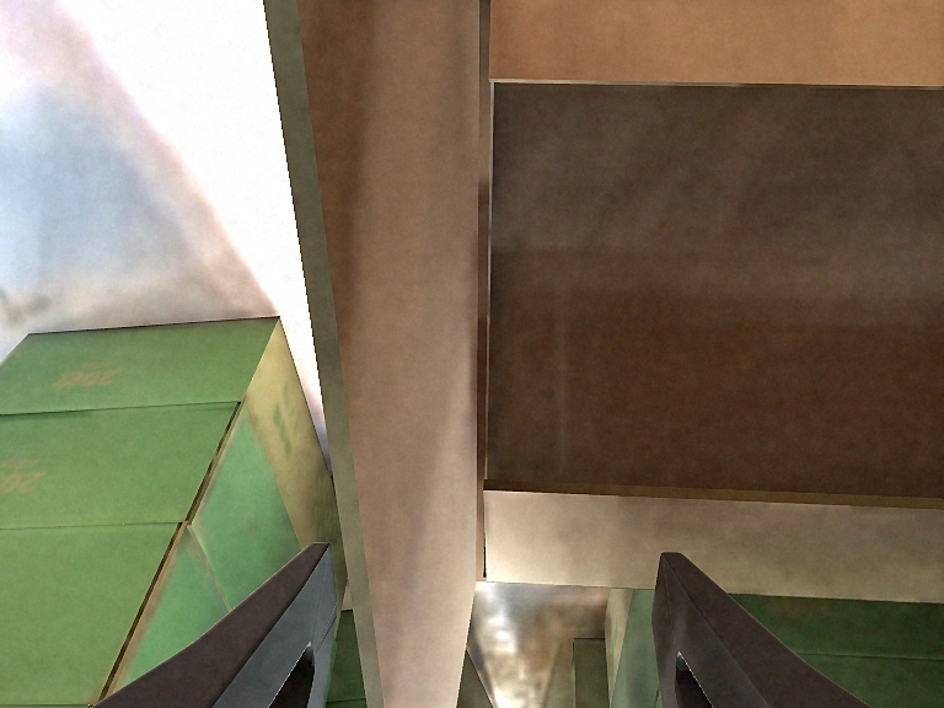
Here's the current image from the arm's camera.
State whether the surface at column 169, row 650 appears left or right of the gripper. Tell me briefly.
Answer:
From what I can see, left.
What's the left-right separation from the fingertips to the surface at column 476, row 357 in millimeters? Tell me briefly.
Answer:
Looks like 5 mm left.
camera image wise should i go up or down to be aiming at the surface at column 937, row 213
Tell me briefly.
Answer:
Shift up.
how far forward must the claw go to be level with the surface at column 937, row 213
In millimeters, please. Tell me briefly.
Answer:
80 mm along the approach axis.
